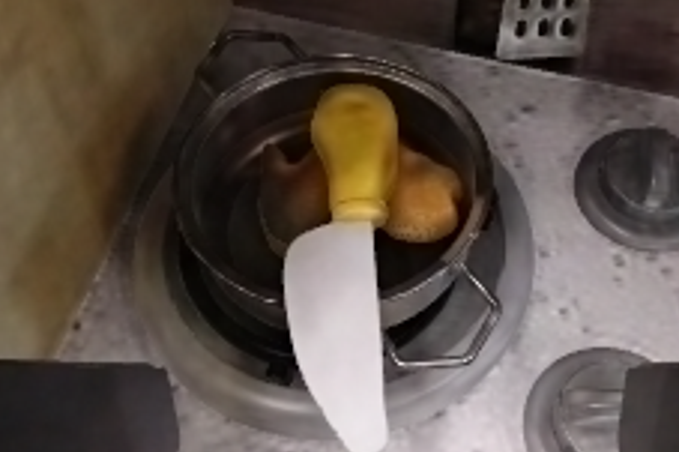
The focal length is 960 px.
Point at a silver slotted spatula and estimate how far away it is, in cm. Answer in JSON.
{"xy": [530, 43], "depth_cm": 33.8}
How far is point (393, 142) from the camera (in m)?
0.298
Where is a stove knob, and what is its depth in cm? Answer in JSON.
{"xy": [662, 175], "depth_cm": 32.9}
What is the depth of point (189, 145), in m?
0.297
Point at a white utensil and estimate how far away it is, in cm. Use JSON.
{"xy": [339, 279], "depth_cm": 26.6}
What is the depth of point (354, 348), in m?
0.252
